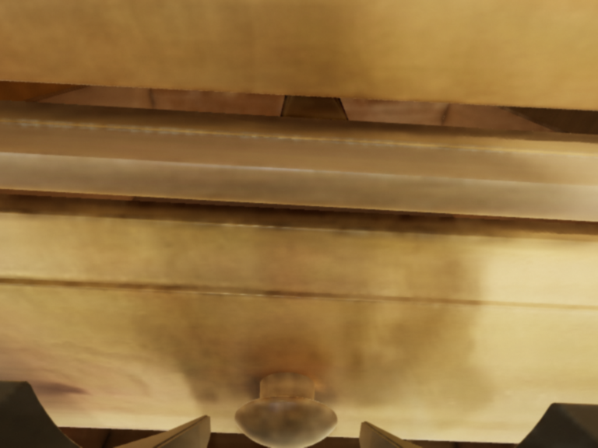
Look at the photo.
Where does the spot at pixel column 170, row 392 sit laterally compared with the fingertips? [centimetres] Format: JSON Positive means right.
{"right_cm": -5.9}

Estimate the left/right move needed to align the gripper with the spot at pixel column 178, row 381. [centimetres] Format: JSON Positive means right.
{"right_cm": -5.2}

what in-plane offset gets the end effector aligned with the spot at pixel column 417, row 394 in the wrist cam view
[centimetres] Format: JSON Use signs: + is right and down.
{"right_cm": 6.6, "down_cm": -1.0}

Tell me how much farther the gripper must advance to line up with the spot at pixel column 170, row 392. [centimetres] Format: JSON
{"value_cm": 1.2}

